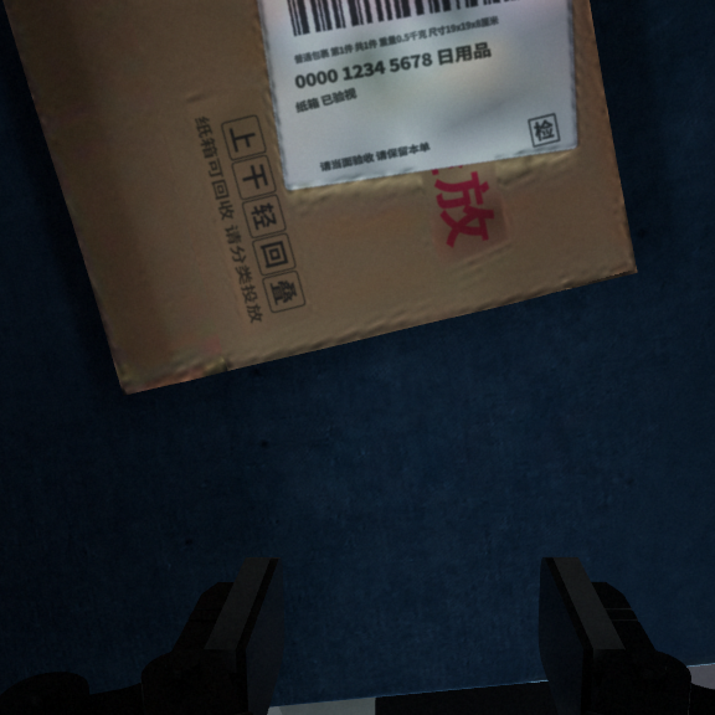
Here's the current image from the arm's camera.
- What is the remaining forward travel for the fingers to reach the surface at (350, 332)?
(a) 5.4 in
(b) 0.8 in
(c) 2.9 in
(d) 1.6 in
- a
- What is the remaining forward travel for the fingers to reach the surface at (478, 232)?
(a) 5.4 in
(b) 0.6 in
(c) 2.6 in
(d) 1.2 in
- a
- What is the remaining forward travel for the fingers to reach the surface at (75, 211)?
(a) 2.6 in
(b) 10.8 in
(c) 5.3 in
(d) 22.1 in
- c
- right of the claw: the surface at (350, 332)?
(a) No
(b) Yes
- a
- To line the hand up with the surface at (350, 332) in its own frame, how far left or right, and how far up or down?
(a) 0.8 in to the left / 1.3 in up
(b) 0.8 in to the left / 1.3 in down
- a
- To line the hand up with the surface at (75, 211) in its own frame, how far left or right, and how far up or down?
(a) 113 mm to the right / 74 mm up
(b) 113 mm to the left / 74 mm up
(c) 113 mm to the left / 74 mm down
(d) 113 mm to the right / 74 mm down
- b
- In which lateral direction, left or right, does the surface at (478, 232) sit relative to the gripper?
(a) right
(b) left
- a
